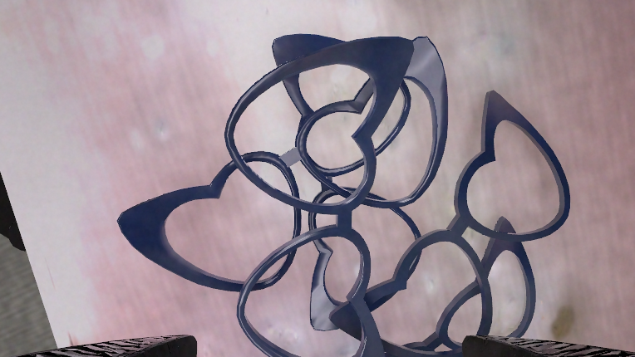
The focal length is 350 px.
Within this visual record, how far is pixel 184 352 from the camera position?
0.098 metres

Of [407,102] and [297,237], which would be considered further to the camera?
[407,102]

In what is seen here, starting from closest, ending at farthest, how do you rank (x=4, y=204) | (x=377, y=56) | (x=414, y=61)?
1. (x=377, y=56)
2. (x=414, y=61)
3. (x=4, y=204)

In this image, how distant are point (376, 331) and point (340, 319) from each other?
0.059ft

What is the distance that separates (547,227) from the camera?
0.535ft

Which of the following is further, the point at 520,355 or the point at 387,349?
the point at 387,349

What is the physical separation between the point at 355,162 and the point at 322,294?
68 mm

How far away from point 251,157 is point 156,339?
0.079 m

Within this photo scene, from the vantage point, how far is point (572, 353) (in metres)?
0.075

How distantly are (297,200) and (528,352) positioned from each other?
8.6cm

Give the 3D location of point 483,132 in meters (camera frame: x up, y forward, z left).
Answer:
(0.021, 0.160, -0.076)

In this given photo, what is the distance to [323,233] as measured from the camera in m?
0.143

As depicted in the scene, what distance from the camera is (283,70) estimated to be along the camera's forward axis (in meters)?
0.113

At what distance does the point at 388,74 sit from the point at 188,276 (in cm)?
11.1

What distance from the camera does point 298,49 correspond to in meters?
0.152

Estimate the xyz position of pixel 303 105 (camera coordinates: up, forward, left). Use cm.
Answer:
(3.4, 16.5, 0.6)

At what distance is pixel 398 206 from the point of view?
15.8cm

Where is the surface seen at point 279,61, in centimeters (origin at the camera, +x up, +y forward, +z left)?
(5.1, 15.4, 1.7)

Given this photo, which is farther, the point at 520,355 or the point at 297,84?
the point at 297,84

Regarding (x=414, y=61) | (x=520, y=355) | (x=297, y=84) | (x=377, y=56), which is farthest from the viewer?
(x=297, y=84)

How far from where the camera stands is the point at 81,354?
0.240 ft

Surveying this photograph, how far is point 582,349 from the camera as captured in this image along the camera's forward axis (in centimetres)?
7.8
